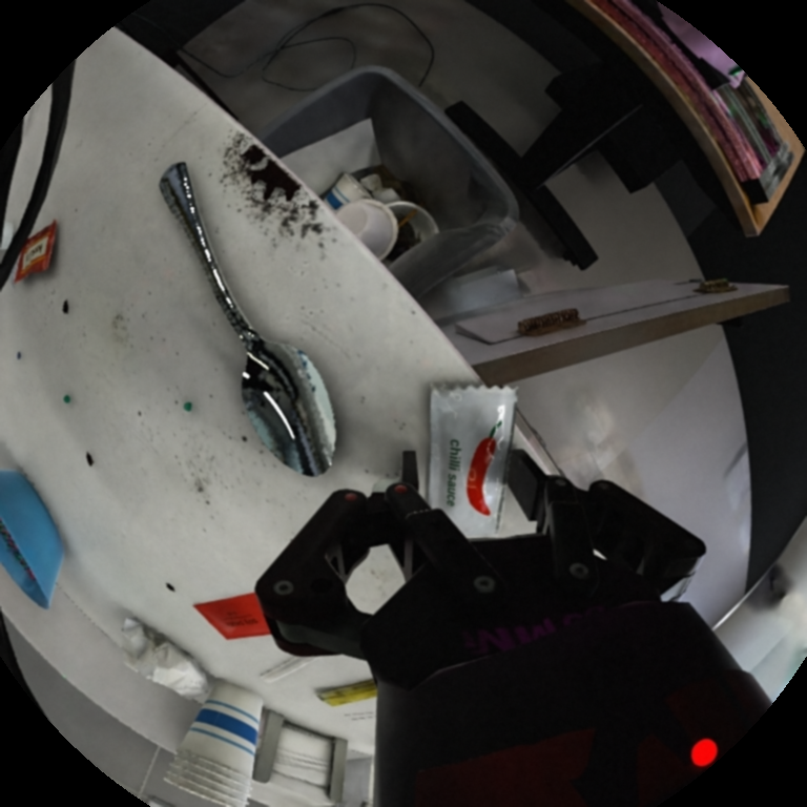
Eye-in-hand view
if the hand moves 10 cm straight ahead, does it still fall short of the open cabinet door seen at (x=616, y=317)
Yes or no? No.
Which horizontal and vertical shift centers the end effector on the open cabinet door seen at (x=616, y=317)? Right by 14.2 cm, then up by 8.5 cm.
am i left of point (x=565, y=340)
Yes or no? Yes.
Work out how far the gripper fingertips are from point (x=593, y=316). 18.5 cm.
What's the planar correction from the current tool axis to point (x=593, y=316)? Right by 13.4 cm, then up by 8.4 cm.
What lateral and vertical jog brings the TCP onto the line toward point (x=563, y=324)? Right by 9.6 cm, then up by 7.5 cm.
